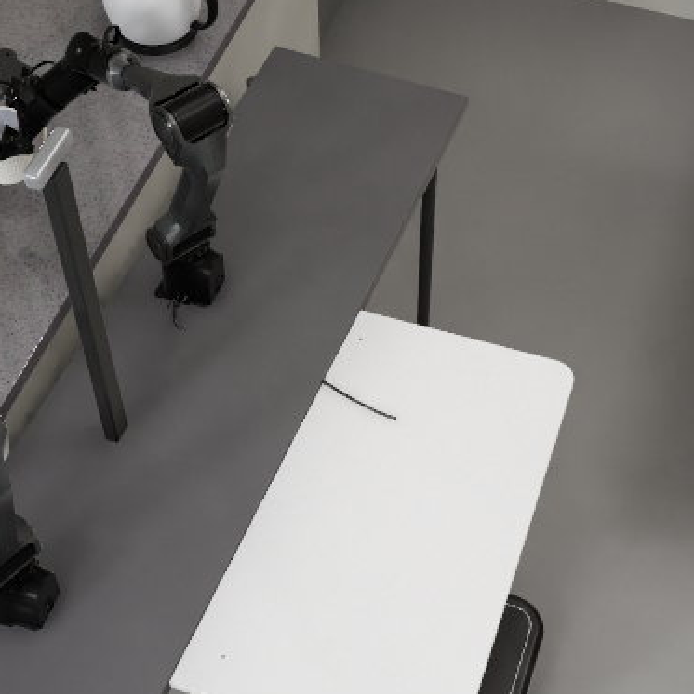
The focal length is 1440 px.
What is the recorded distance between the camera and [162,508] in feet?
6.74

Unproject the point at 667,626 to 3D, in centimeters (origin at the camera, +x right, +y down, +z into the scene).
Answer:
(61.8, 53.9, 276.3)

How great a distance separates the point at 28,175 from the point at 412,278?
67.93 inches

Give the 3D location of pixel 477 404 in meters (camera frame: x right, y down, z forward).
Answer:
(0.197, 0.087, 2.169)

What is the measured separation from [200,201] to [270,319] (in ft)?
0.89

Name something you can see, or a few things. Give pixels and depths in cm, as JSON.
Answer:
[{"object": "kettle", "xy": [146, 19], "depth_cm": 247.2}]

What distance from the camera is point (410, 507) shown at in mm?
2059

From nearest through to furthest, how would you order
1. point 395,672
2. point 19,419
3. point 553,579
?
point 395,672 < point 19,419 < point 553,579

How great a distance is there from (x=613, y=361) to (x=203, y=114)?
1479mm

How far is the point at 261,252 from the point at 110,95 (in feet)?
1.33

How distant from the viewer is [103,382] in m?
2.01

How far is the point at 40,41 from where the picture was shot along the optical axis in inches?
101.46

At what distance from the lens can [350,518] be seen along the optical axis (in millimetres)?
2048

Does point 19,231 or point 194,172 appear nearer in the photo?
point 194,172

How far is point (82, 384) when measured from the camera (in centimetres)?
219.4

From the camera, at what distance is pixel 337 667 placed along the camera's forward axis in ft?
6.25

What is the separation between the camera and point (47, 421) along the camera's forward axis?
215.1cm

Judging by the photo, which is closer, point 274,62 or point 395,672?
point 395,672
